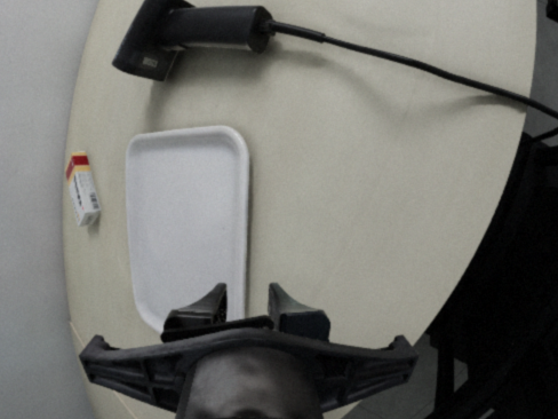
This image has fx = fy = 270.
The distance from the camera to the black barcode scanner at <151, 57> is 22 cm.
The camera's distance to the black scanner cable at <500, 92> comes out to 12 cm.
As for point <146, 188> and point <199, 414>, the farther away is point <146, 188>.
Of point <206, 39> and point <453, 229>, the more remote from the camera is point <206, 39>.
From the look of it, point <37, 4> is 25 cm from the camera.
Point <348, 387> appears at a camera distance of 11 cm.
